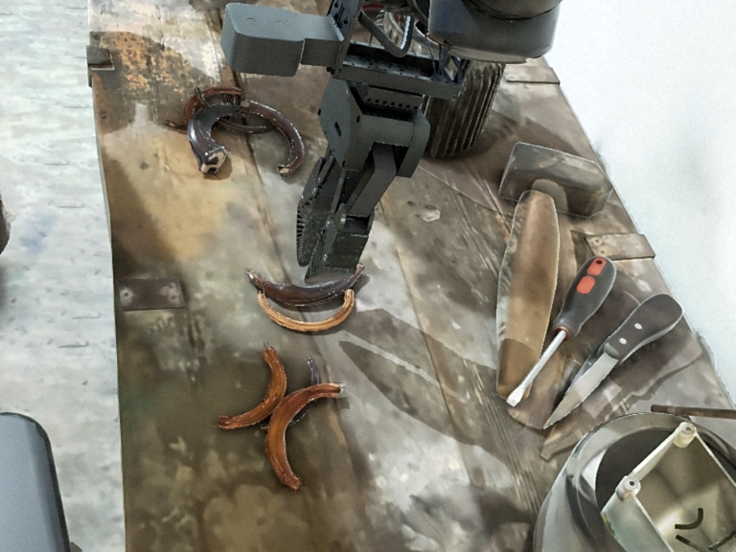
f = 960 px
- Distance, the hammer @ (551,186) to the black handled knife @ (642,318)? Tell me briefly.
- Estimated: 16.7 centimeters.
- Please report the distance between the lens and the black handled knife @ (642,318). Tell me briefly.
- Around 84.0 centimeters.
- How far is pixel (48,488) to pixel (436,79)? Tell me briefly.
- Estimated: 94.0 centimeters.
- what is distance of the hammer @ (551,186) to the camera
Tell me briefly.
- About 93.2 centimeters.
